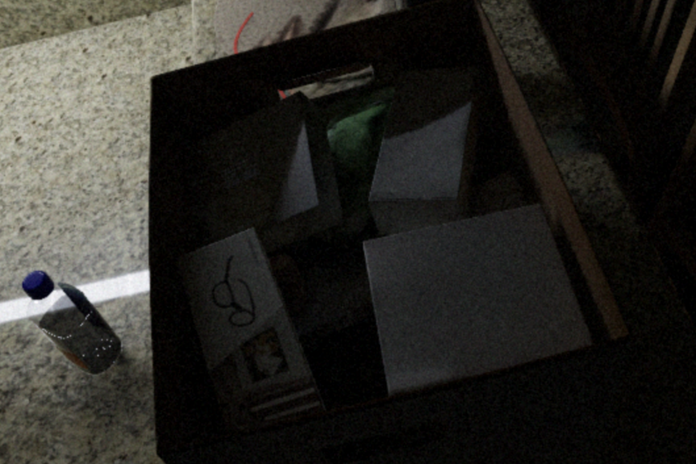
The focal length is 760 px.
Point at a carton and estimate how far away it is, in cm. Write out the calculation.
Pixel: (269, 174)
Opposite edges: (189, 189), (332, 162)
Size in the image = √((332 - 189)² + (189 - 162)²) = 146 px
Physical size ≈ 14.5 cm
Distance = focal length · physical size / size in the image = 760 · 14.5 / 146 = 75.5 cm
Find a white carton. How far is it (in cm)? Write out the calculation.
Pixel: (420, 115)
Opposite edges: (381, 144), (474, 156)
Size in the image = √((474 - 381)² + (156 - 144)²) = 94 px
Physical size ≈ 8.5 cm
Distance = focal length · physical size / size in the image = 760 · 8.5 / 94 = 68.7 cm
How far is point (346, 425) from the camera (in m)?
0.49
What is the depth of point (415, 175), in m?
0.65
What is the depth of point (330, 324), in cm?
69.2
